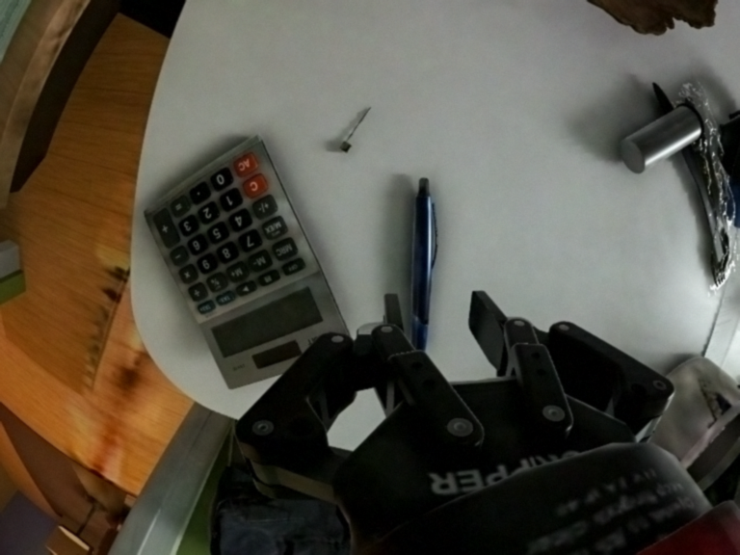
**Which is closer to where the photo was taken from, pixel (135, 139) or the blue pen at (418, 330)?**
I'd say the blue pen at (418, 330).

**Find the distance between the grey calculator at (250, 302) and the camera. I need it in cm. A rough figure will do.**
I'd estimate 20 cm.

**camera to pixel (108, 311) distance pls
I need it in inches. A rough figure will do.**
Close to 41 in.

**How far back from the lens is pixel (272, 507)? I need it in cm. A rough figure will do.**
47 cm from the camera.

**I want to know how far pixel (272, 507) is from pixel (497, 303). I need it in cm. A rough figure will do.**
My estimate is 54 cm.

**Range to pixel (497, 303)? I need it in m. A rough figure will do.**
0.22 m or so.

